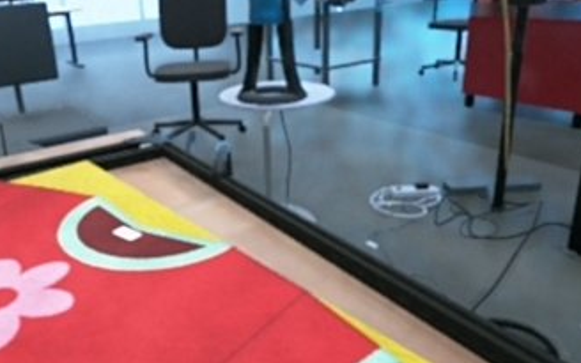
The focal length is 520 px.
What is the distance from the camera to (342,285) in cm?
49.8

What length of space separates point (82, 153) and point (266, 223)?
365 mm

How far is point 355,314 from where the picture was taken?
18.07 inches

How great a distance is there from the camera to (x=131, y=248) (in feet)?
1.246

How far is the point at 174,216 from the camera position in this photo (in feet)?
1.445

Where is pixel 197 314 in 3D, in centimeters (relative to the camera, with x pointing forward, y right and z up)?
(31.0, -5.7, -7.9)

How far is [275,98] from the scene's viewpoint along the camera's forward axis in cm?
204.5

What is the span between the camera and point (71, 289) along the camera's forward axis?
0.329 meters

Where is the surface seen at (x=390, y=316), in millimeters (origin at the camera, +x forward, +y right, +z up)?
(458, 79, -111)

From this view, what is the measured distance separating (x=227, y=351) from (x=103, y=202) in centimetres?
23.3

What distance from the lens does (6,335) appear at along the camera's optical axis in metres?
0.285

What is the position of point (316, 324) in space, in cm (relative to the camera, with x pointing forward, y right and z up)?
(30.5, 1.2, -8.1)

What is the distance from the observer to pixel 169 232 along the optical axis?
40.4 centimetres

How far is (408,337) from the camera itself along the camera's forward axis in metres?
0.434
